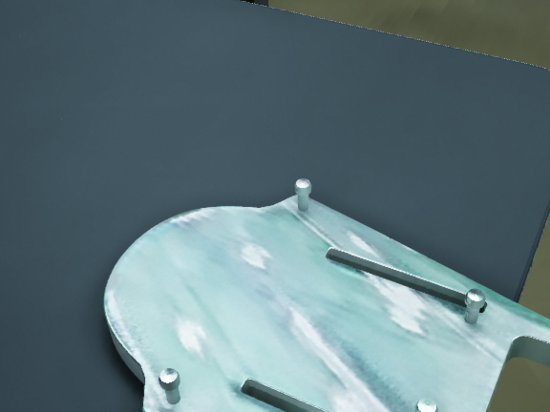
In the depth comparison of the surface at (66,24) and the surface at (412,257), the closer one is the surface at (412,257).
Subtracting the depth of the surface at (308,327) from that of the surface at (275,54) gives 0.238 m.
In the depth comparison of the surface at (398,92) and the surface at (152,207), the closer one is the surface at (152,207).
The surface at (145,360) sits 0.448 m from the camera.
